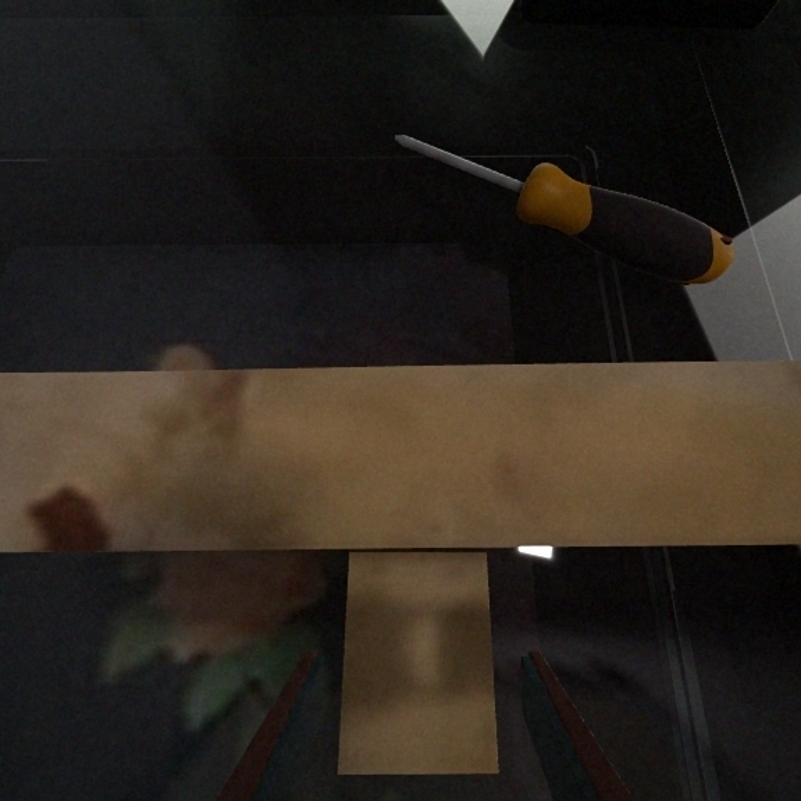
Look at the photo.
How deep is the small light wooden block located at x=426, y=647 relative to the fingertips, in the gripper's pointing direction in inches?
Approximately 0.4 inches.
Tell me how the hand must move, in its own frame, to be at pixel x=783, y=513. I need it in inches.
Travel 6.0 inches right, 2.1 inches up and 0.3 inches forward.
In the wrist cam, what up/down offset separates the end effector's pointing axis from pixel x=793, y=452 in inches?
I'd say 3.1 inches up.
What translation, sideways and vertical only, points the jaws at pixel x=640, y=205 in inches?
Shift 4.3 inches right and 7.9 inches up.
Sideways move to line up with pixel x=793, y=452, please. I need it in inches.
Looks like 6.4 inches right.
